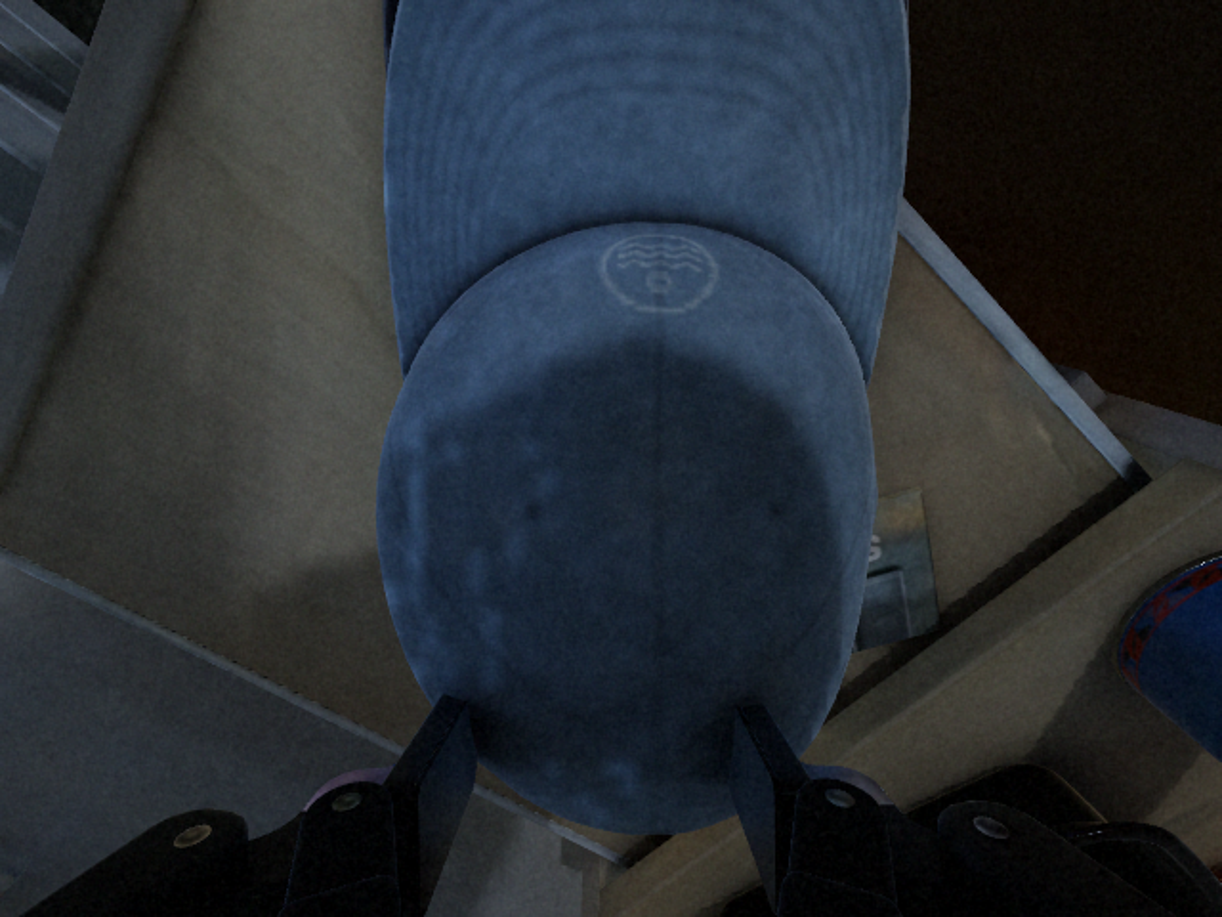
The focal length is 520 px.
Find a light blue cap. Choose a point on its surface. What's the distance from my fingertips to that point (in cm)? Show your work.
Where the fingertips would meet: pixel (601, 719), depth: about 12.4 cm
Light blue cap: pixel (657, 297), depth: about 11.6 cm
Ahead = object depth - fingertip depth = 11.6 - 12.4 = -0.8 cm
Right of the fingertips: about 1.3 cm
Down from the fingertips: about -9.9 cm
Total distance = sqrt(ahead^2 + right^2 + down^2) = sqrt((-0.8)^2 + 1.3^2 + (-9.9)^2) = 10.0 cm
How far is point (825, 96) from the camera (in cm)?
13.2
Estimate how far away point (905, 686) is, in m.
0.232
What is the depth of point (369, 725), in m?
0.275
